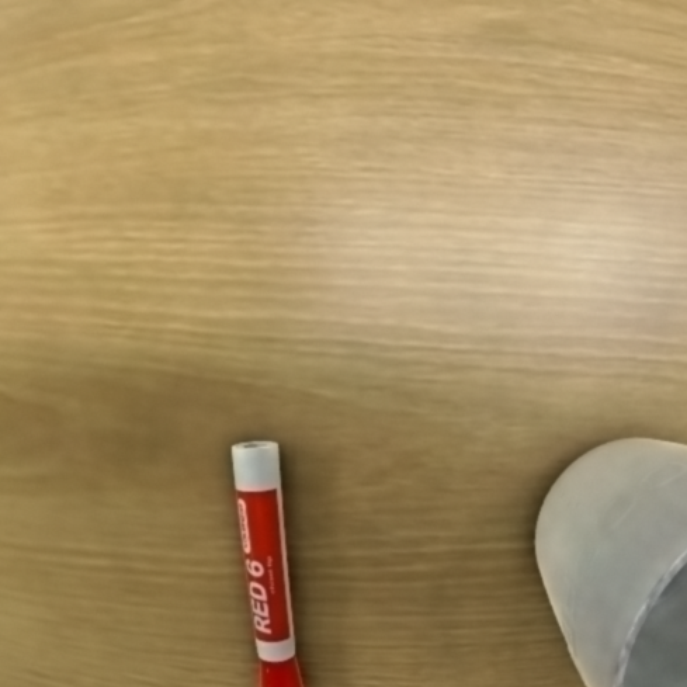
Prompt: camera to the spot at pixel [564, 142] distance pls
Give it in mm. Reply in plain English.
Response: About 244 mm from the camera.

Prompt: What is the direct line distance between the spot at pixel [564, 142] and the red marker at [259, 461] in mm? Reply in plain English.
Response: Close to 176 mm.

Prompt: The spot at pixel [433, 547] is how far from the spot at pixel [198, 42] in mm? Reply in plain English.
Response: Roughly 237 mm.

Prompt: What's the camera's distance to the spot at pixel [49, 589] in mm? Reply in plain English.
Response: Looks like 266 mm.

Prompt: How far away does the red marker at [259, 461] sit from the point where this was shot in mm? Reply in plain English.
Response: Depth: 239 mm.

